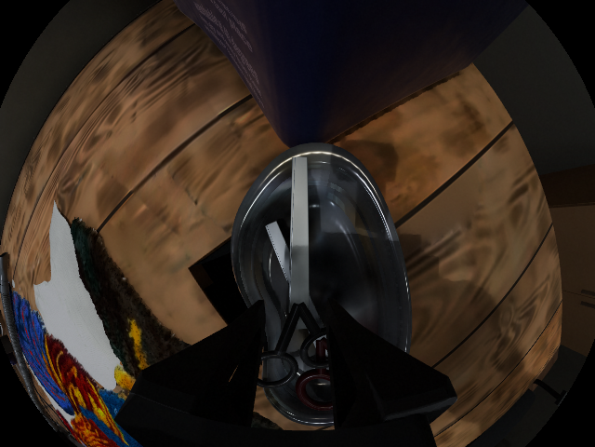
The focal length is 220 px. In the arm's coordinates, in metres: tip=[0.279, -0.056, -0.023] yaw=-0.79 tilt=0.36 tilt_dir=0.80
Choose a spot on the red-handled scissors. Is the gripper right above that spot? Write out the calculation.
Red-handled scissors: pixel (315, 372)
Going straight down, the gripper lands at: (296, 292)
Gap right in the image ≈ 0.015 m
Gap up in the image ≈ -0.073 m
Image right, in the arm's axes = (cos(yaw), sin(yaw)) = (cos(-0.79), sin(-0.79)) = (0.704, -0.710)
Image up, in the arm's axes = (-sin(yaw), cos(yaw)) = (0.710, 0.704)
Move = gap right · image right + gap up · image up = 0.015 · (0.704, -0.710) + (-0.073) · (0.710, 0.704) = (-0.041, -0.062) m
New position = tip + move = (0.279, -0.056) + (-0.041, -0.062) = (0.238, -0.118) m
Length of the move = √((-0.041)² + (-0.062)²) = 0.074 m
Lined up (within 0.02 m)? 0.074 ≥ 0.02, so no
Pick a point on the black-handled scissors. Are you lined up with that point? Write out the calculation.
Black-handled scissors: pixel (302, 318)
Going straight down, the gripper lands at: (296, 292)
Gap right in the image ≈ 0.004 m
Gap up in the image ≈ -0.017 m
Image right, in the arm's axes = (cos(yaw), sin(yaw)) = (cos(-0.79), sin(-0.79)) = (0.704, -0.710)
Image up, in the arm's axes = (-sin(yaw), cos(yaw)) = (0.710, 0.704)
Move = gap right · image right + gap up · image up = 0.004 · (0.704, -0.710) + (-0.017) · (0.710, 0.704) = (-0.009, -0.015) m
New position = tip + move = (0.279, -0.056) + (-0.009, -0.015) = (0.270, -0.071) m
Length of the move = √((-0.009)² + (-0.015)²) = 0.017 m
Lined up (within 0.02 m)? 0.017 < 0.02, so yes
